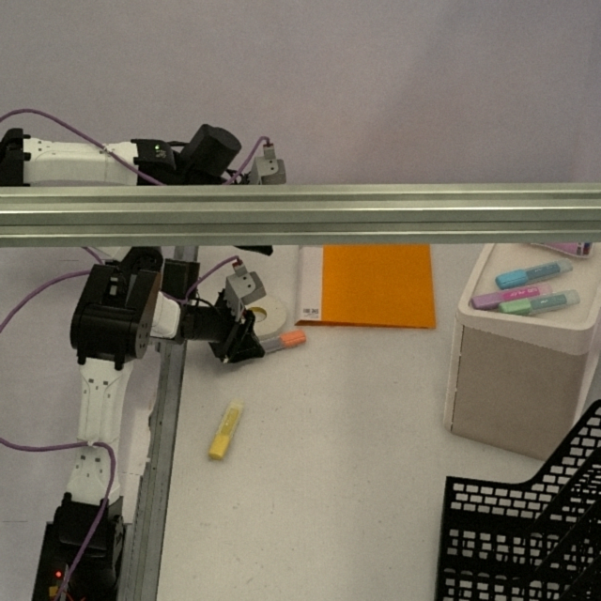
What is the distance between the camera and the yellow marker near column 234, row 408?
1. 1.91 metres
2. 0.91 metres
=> 1
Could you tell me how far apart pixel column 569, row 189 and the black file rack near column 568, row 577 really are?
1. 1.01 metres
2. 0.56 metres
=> 1
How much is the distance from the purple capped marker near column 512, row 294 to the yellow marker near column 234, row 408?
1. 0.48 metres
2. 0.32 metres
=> 1
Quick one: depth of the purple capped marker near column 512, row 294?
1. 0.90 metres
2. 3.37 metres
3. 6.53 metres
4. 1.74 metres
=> 4
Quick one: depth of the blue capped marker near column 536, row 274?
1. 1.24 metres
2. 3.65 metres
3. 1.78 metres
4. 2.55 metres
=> 3
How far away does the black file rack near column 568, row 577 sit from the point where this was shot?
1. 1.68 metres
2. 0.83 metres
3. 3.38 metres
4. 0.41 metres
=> 1
